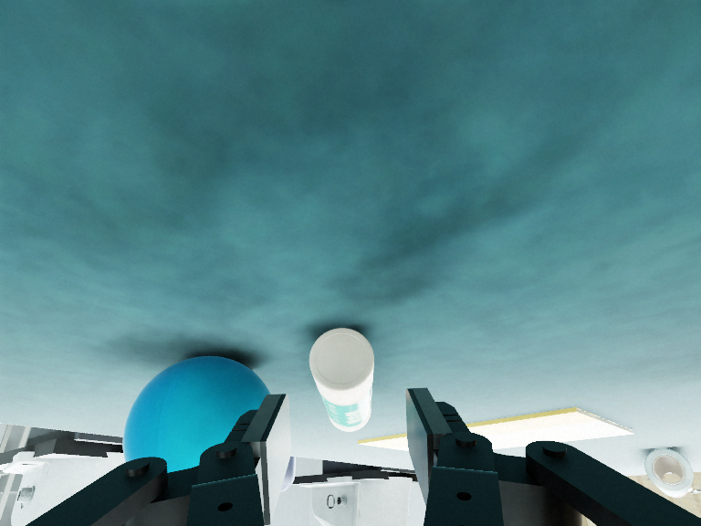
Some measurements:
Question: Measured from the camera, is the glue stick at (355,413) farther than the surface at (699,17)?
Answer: yes

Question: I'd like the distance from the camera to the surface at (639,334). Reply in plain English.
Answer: Along the camera's viewing axis, the surface at (639,334) is 0.191 meters out.

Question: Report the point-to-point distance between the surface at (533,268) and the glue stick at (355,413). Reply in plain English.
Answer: The estimated distance from the glue stick at (355,413) to the surface at (533,268) is 0.111 meters.

